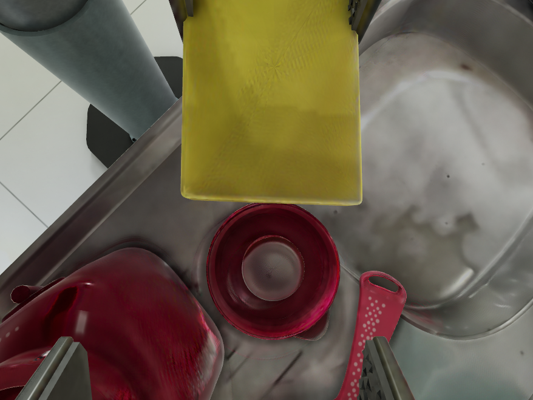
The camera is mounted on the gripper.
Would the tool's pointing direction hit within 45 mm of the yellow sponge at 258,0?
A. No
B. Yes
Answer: A
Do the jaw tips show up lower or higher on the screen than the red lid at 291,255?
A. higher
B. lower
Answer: B
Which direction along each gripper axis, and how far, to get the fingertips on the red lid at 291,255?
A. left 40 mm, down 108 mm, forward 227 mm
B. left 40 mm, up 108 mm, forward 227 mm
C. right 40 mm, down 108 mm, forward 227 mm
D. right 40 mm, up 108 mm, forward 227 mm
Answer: C
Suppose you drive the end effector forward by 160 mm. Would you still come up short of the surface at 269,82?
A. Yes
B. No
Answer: B
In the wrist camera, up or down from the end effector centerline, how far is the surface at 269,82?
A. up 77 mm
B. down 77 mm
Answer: A
